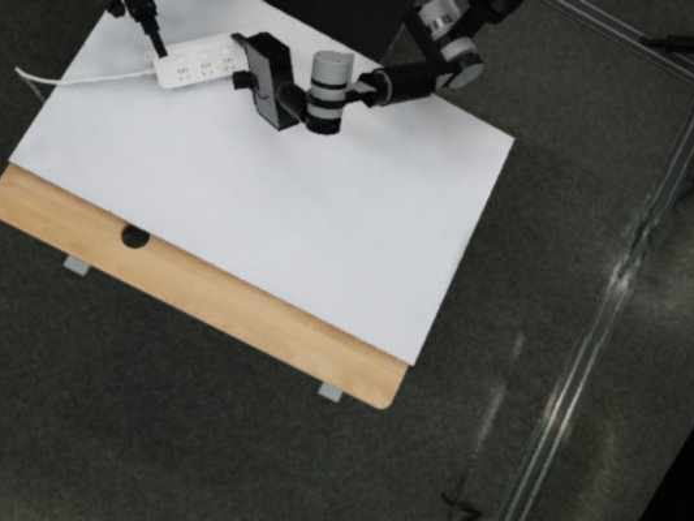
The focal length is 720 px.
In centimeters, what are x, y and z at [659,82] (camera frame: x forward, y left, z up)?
(227.4, -99.9, 56.8)

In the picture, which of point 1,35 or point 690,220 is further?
point 690,220

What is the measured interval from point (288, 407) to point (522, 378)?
2.175ft

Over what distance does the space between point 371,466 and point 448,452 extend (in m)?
0.215

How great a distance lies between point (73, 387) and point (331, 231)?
0.896m

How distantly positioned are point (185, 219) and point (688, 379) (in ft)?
5.198

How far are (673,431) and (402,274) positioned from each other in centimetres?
120.4

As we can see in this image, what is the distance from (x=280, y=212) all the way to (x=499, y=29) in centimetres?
122.9

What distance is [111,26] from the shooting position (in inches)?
53.13

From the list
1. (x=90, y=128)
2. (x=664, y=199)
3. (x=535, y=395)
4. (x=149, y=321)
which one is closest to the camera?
(x=90, y=128)

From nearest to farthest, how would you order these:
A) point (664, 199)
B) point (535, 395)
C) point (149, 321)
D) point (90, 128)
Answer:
point (90, 128)
point (149, 321)
point (535, 395)
point (664, 199)

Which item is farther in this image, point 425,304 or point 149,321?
point 149,321

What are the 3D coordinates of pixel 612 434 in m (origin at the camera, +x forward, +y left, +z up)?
(2.038, -0.759, -0.497)

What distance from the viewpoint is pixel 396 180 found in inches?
54.55

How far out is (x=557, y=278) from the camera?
2097 millimetres

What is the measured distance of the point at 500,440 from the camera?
198.2cm

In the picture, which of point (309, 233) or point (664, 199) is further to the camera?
point (664, 199)

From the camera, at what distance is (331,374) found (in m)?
1.317

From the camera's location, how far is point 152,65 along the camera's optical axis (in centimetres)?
134.9

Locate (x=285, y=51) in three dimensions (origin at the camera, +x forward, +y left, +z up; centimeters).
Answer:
(118.2, 9.9, 34.1)

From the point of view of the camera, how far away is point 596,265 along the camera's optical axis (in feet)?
6.970

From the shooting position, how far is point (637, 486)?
2.022m

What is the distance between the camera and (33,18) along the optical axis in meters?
1.985
